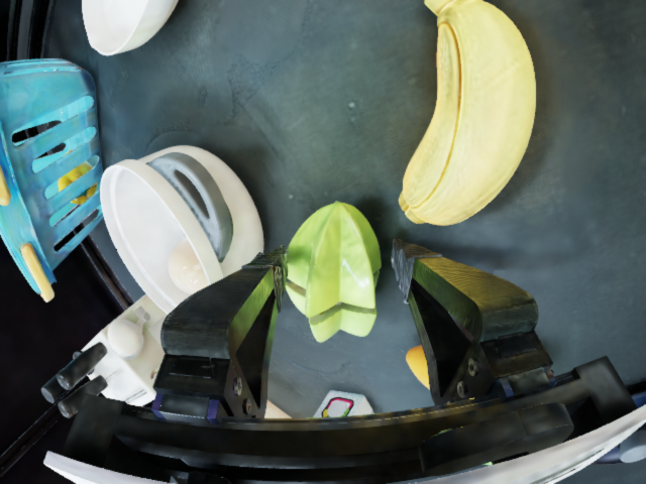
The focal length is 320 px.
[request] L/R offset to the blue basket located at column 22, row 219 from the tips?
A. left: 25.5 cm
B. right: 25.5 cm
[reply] A.
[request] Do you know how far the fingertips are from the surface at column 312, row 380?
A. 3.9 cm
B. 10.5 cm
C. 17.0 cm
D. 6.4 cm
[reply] C.
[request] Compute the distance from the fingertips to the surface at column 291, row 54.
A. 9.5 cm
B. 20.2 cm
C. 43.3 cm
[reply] A.
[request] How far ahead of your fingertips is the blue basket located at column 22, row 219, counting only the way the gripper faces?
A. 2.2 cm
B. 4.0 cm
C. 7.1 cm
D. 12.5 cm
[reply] B.
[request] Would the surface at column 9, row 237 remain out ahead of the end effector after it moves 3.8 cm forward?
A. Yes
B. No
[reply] B.
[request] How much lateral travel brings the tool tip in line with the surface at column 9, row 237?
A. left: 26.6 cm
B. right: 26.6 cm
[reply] A.
